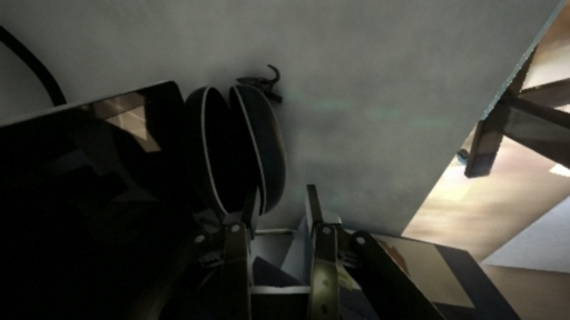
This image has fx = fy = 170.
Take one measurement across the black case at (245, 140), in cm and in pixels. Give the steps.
Real size ≈ 8.2 cm
Endpoints: (181, 144), (282, 139)
Size in pixels = √((282 − 181)² + (144 − 139)²) = 101 px
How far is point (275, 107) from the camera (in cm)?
17.0
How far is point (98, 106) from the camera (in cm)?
8.9
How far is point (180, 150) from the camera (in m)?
0.149
